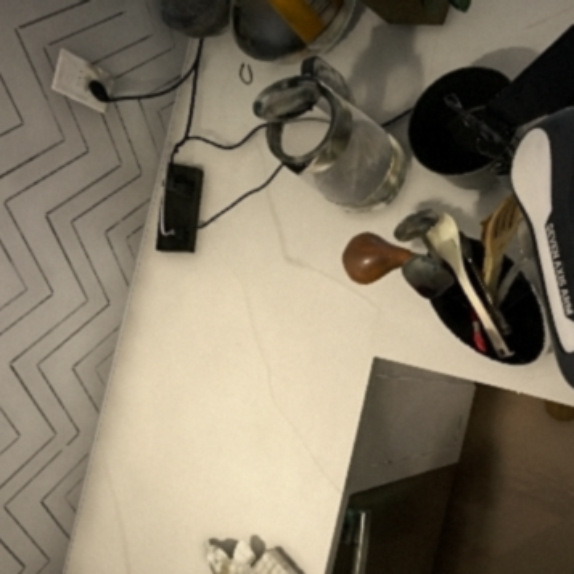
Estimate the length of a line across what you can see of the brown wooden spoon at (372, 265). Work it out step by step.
Actual size ≈ 7.1 cm
Edges: (364, 284), (385, 239)
Apparent size = √((385 − 364)² + (284 − 239)²) = 50 px
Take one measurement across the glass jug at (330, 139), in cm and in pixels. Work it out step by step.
Actual size ≈ 14.7 cm
Edges: (292, 171), (363, 113)
Apparent size = √((363 − 292)² + (171 − 113)²) = 92 px
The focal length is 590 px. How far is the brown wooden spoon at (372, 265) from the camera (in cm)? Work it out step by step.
Distance = focal length × actual size / apparent size = 590 × 7.1 / 50 = 83.8 cm
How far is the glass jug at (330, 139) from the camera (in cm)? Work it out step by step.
Distance = focal length × actual size / apparent size = 590 × 14.7 / 92 = 94.3 cm
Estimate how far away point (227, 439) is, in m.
1.183
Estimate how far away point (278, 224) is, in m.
1.184
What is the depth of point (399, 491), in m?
1.355
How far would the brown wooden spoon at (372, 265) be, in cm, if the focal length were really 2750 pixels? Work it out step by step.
Distance = focal length × actual size / apparent size = 2750 × 7.1 / 50 = 390.5 cm
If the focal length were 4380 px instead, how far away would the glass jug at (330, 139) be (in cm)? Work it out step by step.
Distance = focal length × actual size / apparent size = 4380 × 14.7 / 92 = 699.8 cm
